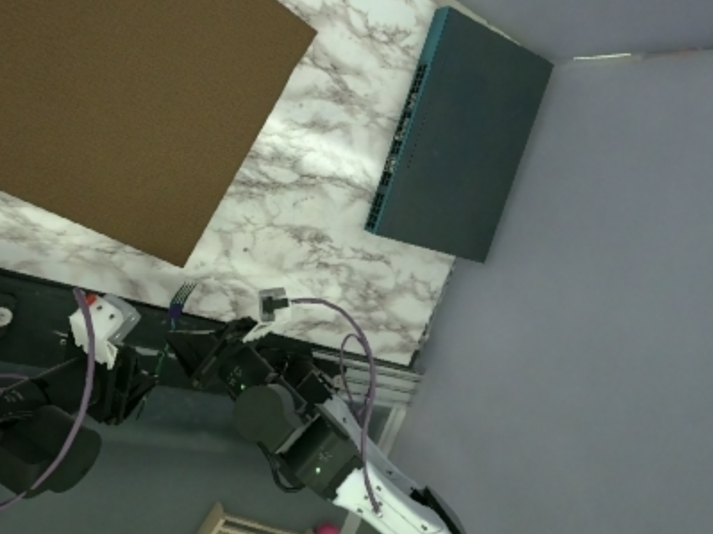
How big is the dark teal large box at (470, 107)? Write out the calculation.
True size ≈ 44.3 cm
Endpoints: (424, 248), (496, 32)
Size in the image = √((496 − 424)² + (248 − 32)²) = 228 px
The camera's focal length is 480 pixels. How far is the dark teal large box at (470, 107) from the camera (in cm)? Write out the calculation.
Distance = focal length × true size / size in the image = 480 × 44.3 / 228 = 93.3 cm
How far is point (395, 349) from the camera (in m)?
1.058
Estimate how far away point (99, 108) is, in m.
0.733
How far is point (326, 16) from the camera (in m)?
0.842
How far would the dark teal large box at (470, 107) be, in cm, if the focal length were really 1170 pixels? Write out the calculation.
Distance = focal length × true size / size in the image = 1170 × 44.3 / 228 = 227.3 cm
